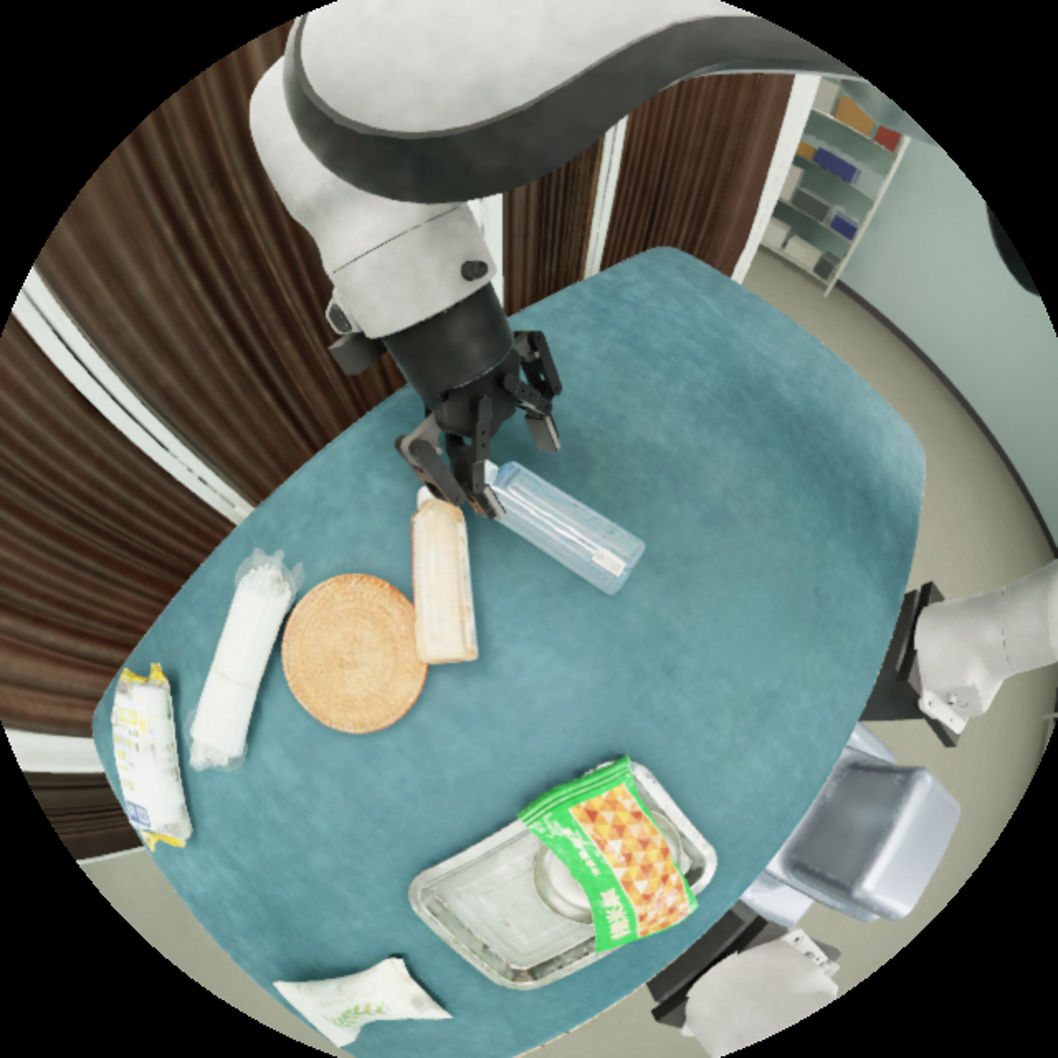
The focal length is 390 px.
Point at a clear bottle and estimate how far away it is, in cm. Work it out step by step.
Position in the image: (552, 519)
Edge pixels: (542, 549), (574, 499)
Size in pixels = sqrt((574 - 542)^2 + (549 - 499)^2) = 59 px
True size: about 5.3 cm
Depth = focal length * true size / size in pixels = 390 * 5.3 / 59 = 35.0 cm
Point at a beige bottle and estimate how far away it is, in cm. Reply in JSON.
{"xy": [450, 619], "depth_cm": 29.8}
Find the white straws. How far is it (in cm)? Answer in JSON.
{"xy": [222, 724], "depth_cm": 25.0}
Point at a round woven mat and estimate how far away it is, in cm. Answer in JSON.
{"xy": [334, 632], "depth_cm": 32.8}
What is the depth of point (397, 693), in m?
0.309
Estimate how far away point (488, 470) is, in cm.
35.9
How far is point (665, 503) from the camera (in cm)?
39.6
